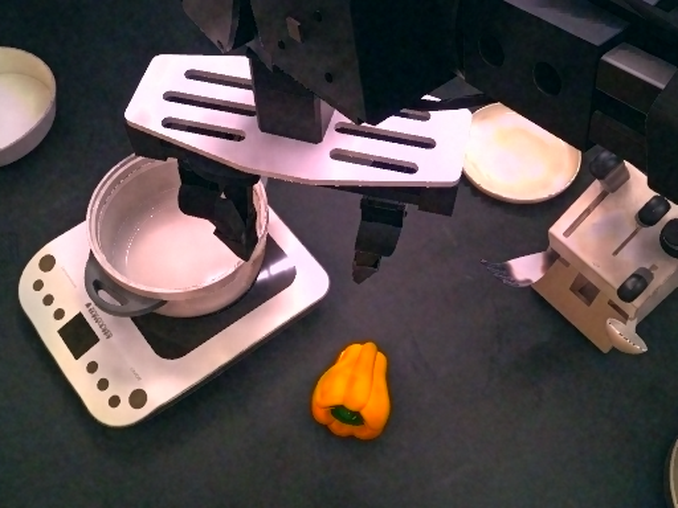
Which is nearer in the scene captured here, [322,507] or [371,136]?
[371,136]

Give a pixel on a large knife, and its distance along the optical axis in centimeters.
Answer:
[611, 168], 39.7 centimeters

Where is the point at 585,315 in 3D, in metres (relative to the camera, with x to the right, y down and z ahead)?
(0.170, 0.042, 0.517)

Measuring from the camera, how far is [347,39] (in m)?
0.157

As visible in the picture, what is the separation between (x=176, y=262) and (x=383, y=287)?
15.1 centimetres

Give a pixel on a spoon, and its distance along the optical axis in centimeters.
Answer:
(630,339), 46.6 centimeters

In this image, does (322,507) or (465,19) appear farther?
(322,507)

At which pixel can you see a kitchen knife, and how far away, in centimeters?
(660, 211), 38.3 centimeters

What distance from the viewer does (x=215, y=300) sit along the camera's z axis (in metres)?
0.482

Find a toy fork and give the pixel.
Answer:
[517, 269]

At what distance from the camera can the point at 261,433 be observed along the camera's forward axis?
50.4cm

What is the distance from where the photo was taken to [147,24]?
0.687m

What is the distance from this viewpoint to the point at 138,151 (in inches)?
13.67

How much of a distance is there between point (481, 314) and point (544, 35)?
0.421 metres

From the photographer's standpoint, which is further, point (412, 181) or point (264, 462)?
point (264, 462)

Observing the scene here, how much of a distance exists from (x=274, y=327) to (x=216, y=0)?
0.285 metres

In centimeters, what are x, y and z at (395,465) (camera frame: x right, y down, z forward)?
(3.7, 13.9, 49.4)

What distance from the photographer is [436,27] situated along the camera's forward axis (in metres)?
0.165

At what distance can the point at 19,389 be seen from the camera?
1.694ft

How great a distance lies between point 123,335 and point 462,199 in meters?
0.279

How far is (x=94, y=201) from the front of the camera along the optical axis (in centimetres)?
48.5
